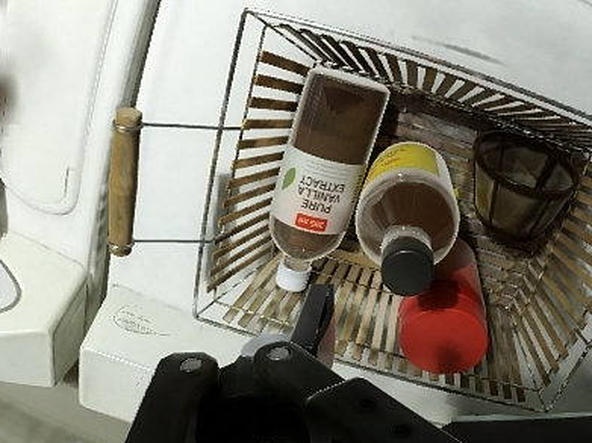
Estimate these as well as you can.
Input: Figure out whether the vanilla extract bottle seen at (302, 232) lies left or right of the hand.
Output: left
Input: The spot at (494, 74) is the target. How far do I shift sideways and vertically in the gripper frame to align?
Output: 6 centimeters to the right, 6 centimeters up
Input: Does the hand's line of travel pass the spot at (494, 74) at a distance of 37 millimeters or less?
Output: no
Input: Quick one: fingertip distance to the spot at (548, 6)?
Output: approximately 32 centimeters
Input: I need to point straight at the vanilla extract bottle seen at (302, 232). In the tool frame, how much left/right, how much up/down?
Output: 10 centimeters to the left, 6 centimeters down
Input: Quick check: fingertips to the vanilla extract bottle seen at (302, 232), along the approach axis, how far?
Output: approximately 23 centimeters
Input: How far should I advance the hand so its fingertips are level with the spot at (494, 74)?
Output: approximately 29 centimeters
